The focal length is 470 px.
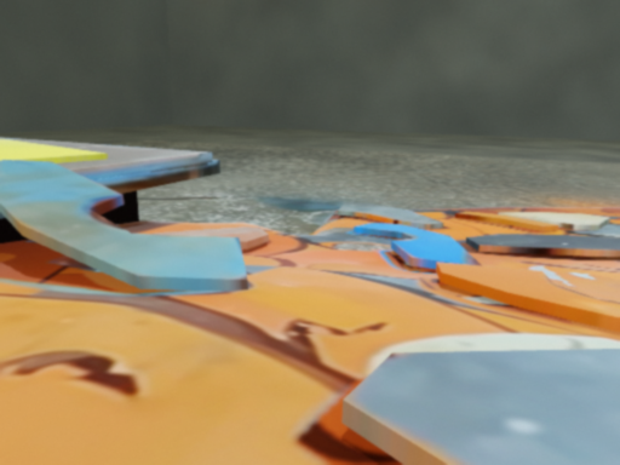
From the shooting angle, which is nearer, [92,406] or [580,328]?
[92,406]

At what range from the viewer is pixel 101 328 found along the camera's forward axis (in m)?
0.138

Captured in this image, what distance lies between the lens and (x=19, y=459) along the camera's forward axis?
0.080 metres

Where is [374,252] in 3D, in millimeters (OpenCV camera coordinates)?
(44, 14, 319)

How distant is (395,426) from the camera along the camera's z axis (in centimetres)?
7.1

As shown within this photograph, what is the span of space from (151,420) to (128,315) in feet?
0.218

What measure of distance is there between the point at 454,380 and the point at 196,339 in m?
0.071

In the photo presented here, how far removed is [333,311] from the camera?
15.5 centimetres

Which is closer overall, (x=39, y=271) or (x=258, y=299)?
(x=258, y=299)

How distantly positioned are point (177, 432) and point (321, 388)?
0.099ft

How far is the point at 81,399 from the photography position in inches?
3.89

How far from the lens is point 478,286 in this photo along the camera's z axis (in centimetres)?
18.4

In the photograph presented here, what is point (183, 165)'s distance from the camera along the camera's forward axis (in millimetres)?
368

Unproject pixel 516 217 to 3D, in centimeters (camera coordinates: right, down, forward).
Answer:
(20.2, -1.5, 45.9)

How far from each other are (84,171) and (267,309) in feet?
0.631

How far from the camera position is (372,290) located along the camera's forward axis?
0.636 feet

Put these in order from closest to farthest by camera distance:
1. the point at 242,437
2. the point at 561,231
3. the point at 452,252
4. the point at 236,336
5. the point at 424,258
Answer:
the point at 242,437
the point at 236,336
the point at 424,258
the point at 452,252
the point at 561,231
